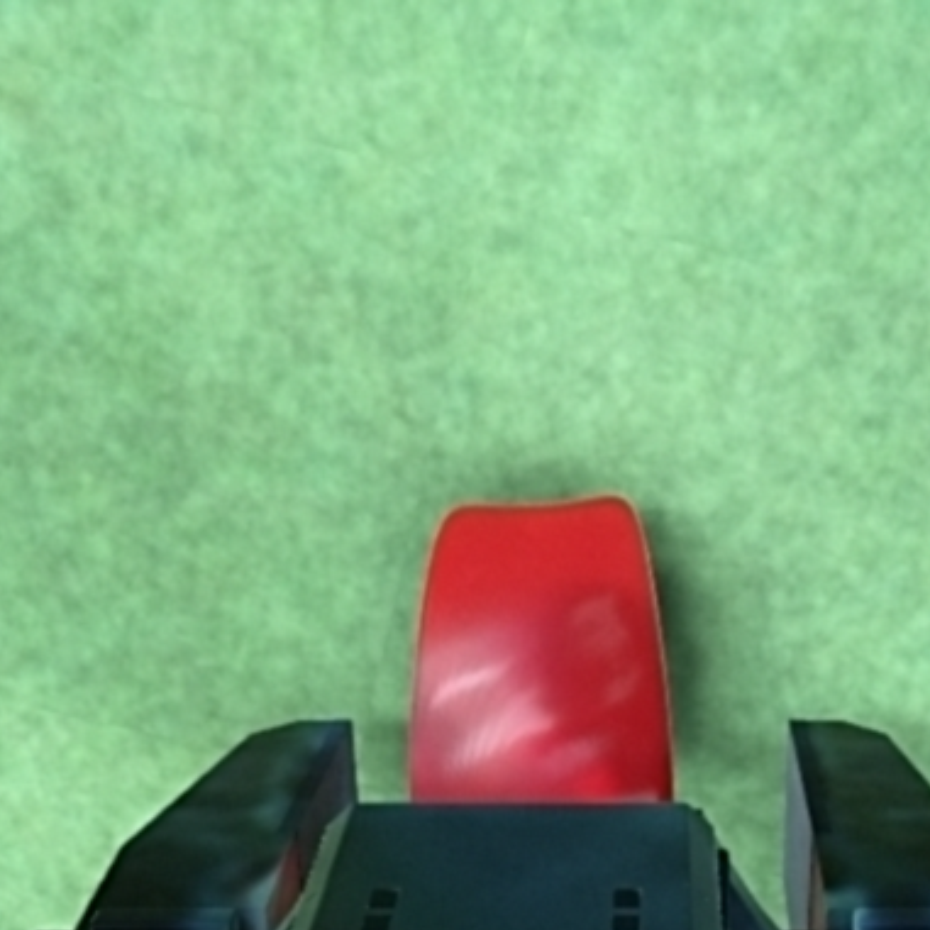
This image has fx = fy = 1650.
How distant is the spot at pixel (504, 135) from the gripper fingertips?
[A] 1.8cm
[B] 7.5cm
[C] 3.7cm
B
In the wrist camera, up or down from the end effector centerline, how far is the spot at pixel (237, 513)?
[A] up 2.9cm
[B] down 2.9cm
A
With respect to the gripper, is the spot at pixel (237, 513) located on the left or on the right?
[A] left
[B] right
A
